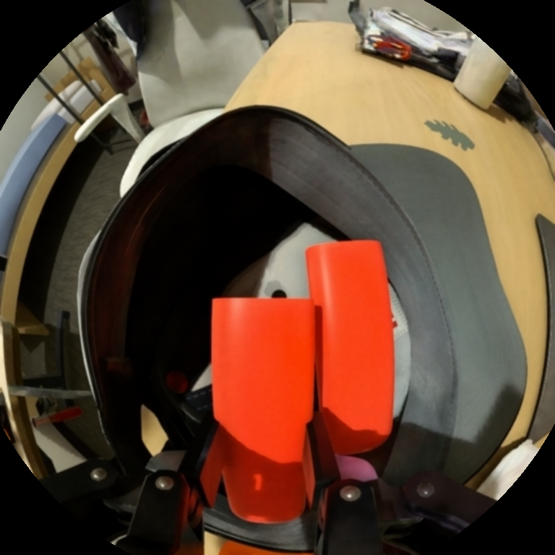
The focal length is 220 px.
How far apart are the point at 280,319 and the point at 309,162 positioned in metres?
0.06

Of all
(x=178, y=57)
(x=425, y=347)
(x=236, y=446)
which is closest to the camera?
(x=236, y=446)

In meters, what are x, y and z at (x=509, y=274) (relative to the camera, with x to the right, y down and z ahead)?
(0.185, -0.003, 0.101)

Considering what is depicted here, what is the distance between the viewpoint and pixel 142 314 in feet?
0.34

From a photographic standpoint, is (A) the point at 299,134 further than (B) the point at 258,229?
No

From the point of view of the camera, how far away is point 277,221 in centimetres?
12.1

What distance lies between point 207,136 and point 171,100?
2.708 feet

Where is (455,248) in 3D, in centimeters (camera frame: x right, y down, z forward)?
(10.6, -1.7, 9.8)

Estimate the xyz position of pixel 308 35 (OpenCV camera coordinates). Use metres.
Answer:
(0.055, -0.431, 0.205)

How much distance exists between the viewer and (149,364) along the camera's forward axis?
106mm

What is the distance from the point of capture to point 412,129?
13.5 centimetres

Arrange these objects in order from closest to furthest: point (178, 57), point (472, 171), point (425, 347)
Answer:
point (425, 347) < point (472, 171) < point (178, 57)

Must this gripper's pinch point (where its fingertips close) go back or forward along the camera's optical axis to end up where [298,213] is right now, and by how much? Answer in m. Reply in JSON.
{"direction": "forward", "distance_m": 0.041}

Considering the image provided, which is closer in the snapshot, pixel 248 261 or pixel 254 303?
pixel 254 303

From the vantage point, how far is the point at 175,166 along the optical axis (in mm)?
63

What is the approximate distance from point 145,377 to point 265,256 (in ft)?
0.33

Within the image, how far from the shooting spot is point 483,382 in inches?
2.78

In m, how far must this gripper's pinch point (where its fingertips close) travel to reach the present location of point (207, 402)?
0.03

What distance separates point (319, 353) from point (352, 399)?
26mm

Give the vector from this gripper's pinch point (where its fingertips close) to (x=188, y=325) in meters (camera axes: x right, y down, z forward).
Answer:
(-0.038, -0.041, 0.022)

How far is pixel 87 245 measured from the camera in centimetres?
107.2

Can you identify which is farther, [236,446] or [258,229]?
[258,229]

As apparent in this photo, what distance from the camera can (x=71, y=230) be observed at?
1135mm

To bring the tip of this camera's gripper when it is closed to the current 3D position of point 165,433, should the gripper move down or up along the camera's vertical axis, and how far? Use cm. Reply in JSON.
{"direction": "down", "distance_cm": 3.5}

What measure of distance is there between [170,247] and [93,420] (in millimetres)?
1644

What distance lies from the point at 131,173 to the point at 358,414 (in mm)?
790

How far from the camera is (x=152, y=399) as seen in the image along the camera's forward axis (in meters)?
0.10
